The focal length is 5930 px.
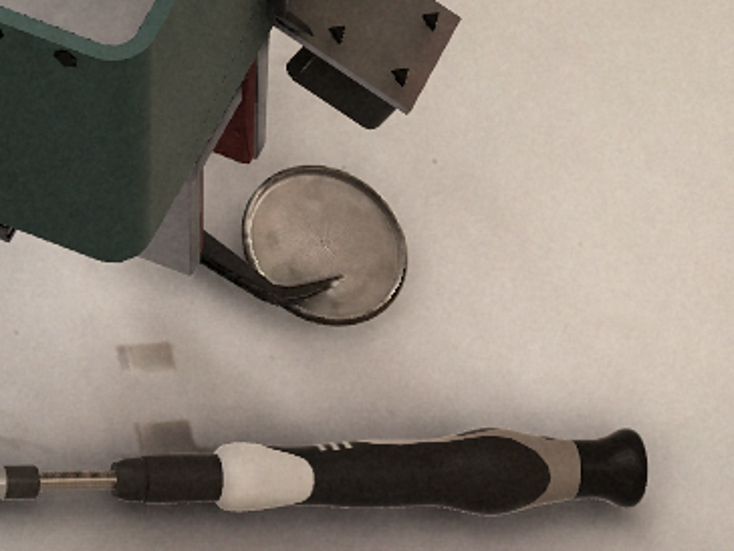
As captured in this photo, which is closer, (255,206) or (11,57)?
(11,57)

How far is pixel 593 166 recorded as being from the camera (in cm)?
139.1

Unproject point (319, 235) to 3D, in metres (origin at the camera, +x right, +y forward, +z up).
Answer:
(-0.011, 1.356, 0.009)

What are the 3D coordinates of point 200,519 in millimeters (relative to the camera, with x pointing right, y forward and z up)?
(-37, 1316, -54)

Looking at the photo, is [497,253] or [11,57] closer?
[11,57]

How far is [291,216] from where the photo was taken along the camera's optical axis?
1.355m

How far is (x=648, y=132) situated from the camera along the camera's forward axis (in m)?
1.400

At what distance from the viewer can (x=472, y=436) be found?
1328mm

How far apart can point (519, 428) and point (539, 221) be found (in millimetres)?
54

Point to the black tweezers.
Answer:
(242, 275)

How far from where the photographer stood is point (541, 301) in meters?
1.370

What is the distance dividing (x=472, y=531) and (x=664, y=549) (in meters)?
0.047

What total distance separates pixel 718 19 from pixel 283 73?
0.379 ft

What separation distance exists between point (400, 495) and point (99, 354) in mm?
74

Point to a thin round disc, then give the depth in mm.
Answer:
[351,239], 1358 mm

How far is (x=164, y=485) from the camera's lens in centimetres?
130.3

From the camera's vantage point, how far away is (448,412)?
1.349 m

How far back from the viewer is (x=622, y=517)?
53.27 inches

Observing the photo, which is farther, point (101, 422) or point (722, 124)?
point (722, 124)
